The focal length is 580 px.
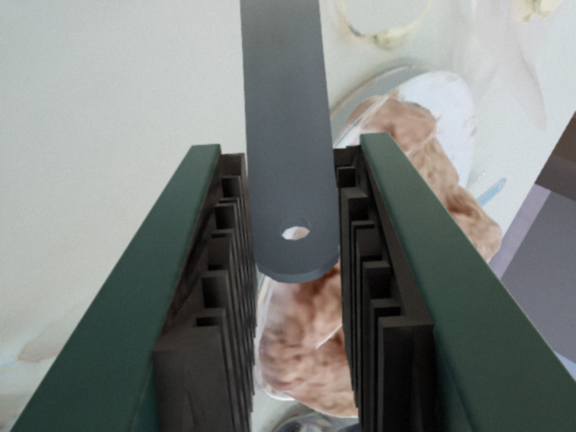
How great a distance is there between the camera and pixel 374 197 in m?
0.061

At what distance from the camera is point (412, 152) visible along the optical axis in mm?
306

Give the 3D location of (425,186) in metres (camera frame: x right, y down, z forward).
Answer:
(0.014, -0.003, 0.060)

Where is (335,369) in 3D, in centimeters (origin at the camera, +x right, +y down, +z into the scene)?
(2.6, 8.5, 31.8)

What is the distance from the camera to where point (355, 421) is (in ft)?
1.559

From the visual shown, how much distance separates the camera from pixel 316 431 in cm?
42.4

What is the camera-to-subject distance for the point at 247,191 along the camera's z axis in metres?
0.077

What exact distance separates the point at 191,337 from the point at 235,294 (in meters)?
0.014

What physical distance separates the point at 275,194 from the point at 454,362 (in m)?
0.057

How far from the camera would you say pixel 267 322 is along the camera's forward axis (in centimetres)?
30.6

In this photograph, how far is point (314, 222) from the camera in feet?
0.277

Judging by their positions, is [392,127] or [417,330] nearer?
[417,330]

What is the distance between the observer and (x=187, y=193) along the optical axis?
2.48 inches

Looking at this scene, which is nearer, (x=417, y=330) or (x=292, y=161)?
(x=417, y=330)

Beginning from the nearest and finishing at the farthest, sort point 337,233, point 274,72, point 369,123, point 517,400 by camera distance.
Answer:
point 517,400 < point 337,233 < point 274,72 < point 369,123

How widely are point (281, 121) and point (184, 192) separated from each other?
4.6 cm

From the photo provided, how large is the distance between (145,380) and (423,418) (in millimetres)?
18
